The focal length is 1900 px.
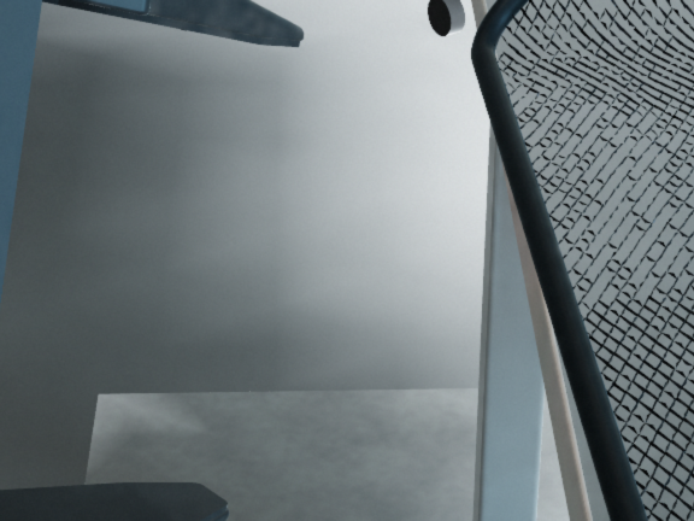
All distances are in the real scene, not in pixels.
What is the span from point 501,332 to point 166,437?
0.582 metres

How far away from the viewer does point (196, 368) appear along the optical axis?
6.393 feet

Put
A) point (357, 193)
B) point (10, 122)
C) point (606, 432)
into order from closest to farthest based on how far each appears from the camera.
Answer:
point (10, 122), point (606, 432), point (357, 193)

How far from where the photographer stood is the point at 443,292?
207.0 cm

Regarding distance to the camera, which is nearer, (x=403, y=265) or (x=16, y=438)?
(x=16, y=438)

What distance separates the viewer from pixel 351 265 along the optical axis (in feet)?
6.945

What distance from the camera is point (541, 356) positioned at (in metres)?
0.701

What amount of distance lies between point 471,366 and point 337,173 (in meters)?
0.429

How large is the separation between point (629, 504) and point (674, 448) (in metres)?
0.319

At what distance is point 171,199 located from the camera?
7.358 feet

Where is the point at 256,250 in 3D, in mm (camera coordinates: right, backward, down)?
(-103, -2145, -12)

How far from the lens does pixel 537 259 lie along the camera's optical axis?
0.376 meters

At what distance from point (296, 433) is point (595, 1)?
991 millimetres

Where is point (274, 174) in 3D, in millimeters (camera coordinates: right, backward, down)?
(-88, -2294, -104)

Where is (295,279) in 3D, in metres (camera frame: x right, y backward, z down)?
(-0.056, -2.093, 0.021)

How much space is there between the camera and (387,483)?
1788 mm

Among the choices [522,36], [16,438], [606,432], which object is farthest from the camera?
[16,438]

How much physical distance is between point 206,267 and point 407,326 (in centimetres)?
25.0

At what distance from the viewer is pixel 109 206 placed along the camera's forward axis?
7.311 ft

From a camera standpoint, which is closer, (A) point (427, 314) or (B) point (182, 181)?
(A) point (427, 314)

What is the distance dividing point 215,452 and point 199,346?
0.600 ft

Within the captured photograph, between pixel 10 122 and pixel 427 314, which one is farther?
pixel 427 314

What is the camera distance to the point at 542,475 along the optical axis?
1.797 m
